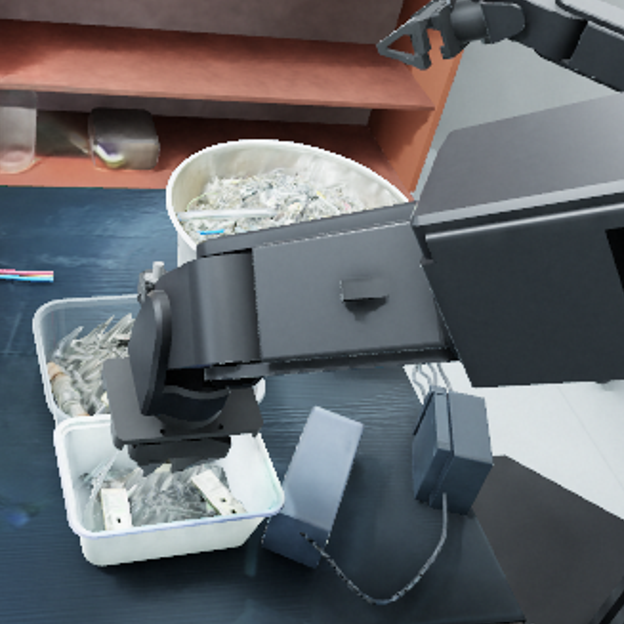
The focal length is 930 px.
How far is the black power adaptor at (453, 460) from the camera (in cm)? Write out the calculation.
Physical size ≈ 10.6 cm
Opposite edges: (453, 391), (453, 512)
Size in the image = 512 − 391 = 121 px
Depth = focal length × physical size / size in the image = 930 × 10.6 / 121 = 81.5 cm
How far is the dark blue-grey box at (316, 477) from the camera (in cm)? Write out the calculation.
Physical size ≈ 13.3 cm
Opposite edges: (287, 557), (340, 416)
Size in the image = √((340 − 287)² + (557 − 416)²) = 151 px
Depth = focal length × physical size / size in the image = 930 × 13.3 / 151 = 81.9 cm
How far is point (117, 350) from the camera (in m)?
0.86
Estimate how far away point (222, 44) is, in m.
2.42
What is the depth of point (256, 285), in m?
0.48
